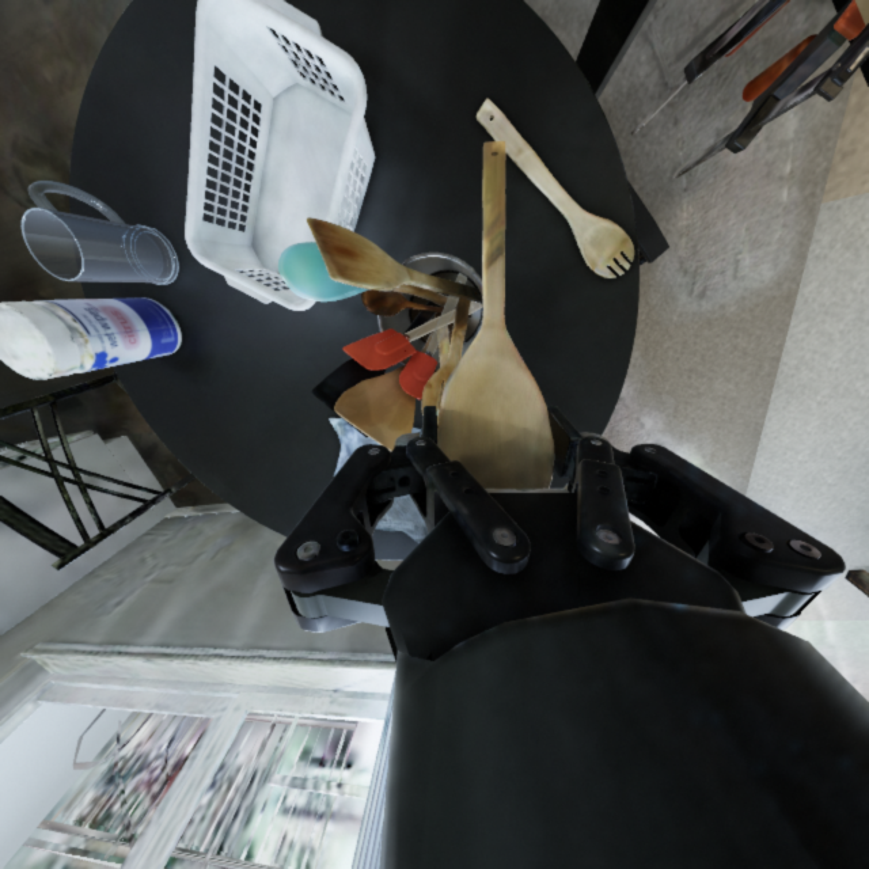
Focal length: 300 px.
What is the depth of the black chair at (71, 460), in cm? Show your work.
Real size ≈ 45.5 cm
Opposite edges: (30, 399), (119, 530)
Size in the image = √((119 − 30)² + (530 − 399)²) = 158 px
Distance = focal length × real size / size in the image = 300 × 45.5 / 158 = 86.4 cm
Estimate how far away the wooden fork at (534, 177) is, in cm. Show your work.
Real size ≈ 29.1 cm
Opposite edges: (480, 123), (627, 270)
Size in the image = √((627 − 480)² + (270 − 123)²) = 208 px
Distance = focal length × real size / size in the image = 300 × 29.1 / 208 = 42.0 cm
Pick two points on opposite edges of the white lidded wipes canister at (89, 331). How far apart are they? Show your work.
Real size ≈ 11.6 cm
Opposite edges: (89, 298), (91, 370)
Size in the image = √((91 − 89)² + (370 − 298)²) = 72 px
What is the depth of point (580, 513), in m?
0.08
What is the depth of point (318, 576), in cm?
7.2
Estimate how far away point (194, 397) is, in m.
0.67
